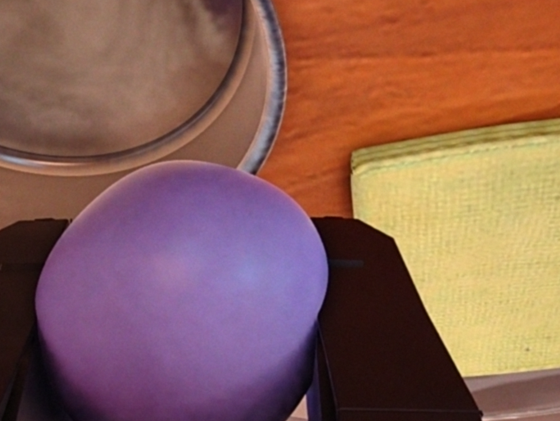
closer: point [360, 307] or point [216, 44]	point [360, 307]
camera depth of the purple toy eggplant located at [219, 298]	76 mm
lens-to-point [310, 185] distance	186 mm
distance camera to point [188, 247]	77 mm
point [558, 55] camera depth	160 mm
camera-to-point [335, 138] distance	174 mm
straight-line distance the purple toy eggplant located at [219, 298] to point [335, 138]	104 mm
point [521, 69] distance to camera	162 mm
